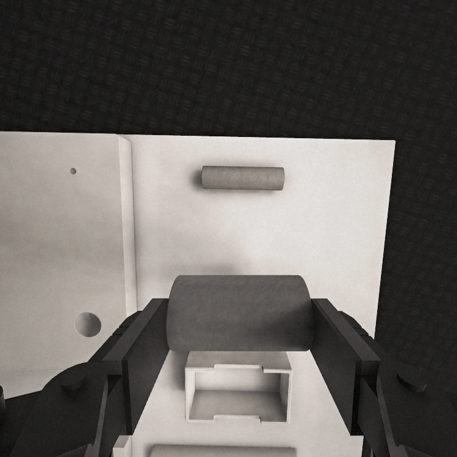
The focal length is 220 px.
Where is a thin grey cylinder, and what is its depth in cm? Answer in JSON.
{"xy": [242, 179], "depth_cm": 12.6}
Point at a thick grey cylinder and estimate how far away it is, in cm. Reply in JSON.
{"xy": [197, 308], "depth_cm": 8.7}
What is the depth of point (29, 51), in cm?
13.7
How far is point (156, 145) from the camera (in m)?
0.138
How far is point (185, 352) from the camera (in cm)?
15.5
